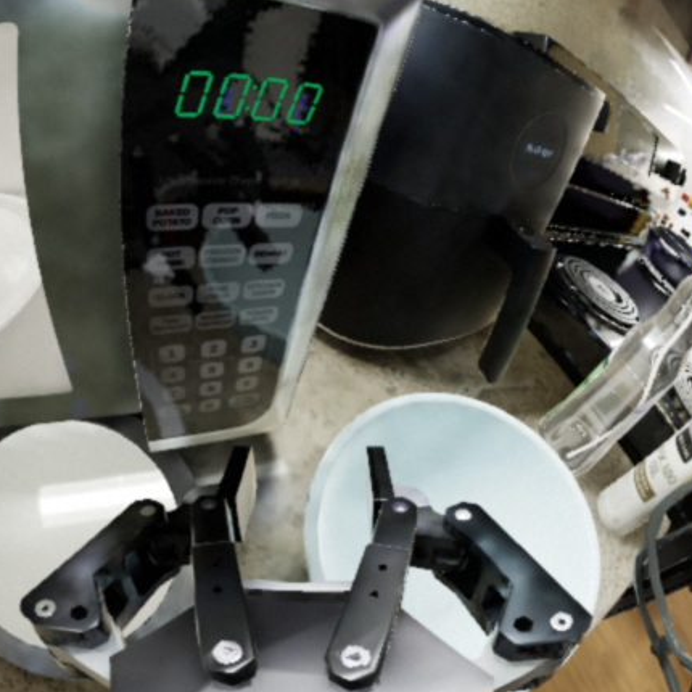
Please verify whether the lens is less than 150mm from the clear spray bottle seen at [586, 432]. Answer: no
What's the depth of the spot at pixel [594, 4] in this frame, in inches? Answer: approx. 17in
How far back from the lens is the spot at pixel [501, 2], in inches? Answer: approx. 16in
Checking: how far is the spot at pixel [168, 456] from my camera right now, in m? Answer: approx. 0.24m
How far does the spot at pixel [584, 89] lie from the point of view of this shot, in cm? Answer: approx. 23cm
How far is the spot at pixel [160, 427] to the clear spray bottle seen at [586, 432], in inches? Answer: approx. 13in
